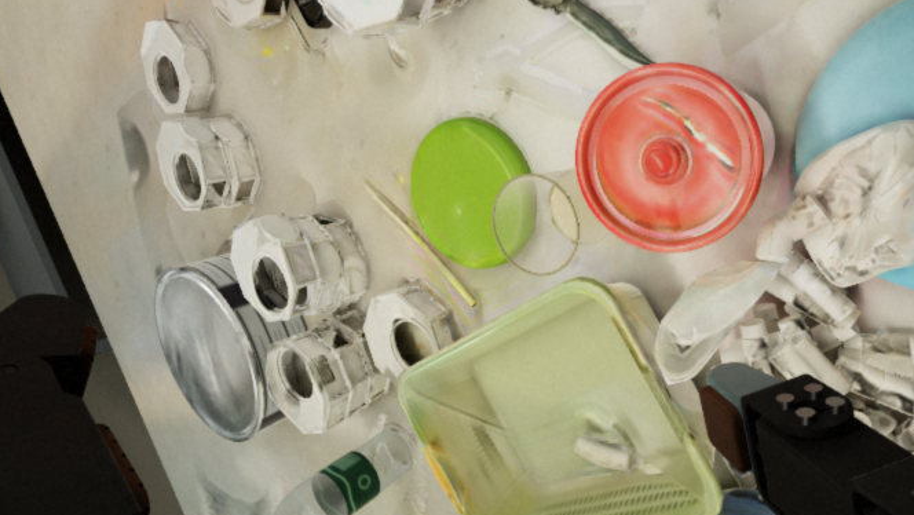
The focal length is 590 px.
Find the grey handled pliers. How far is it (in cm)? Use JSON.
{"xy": [562, 0], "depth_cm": 46.5}
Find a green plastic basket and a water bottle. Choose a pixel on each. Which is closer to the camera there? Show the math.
Green plastic basket: at (570, 375), depth ≈ 58.0 cm
Water bottle: at (351, 484), depth ≈ 69.4 cm
Depths: 58.0 < 69.4
Closer: green plastic basket
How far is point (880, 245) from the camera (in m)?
0.347
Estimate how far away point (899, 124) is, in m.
0.337
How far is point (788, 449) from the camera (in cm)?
12.5
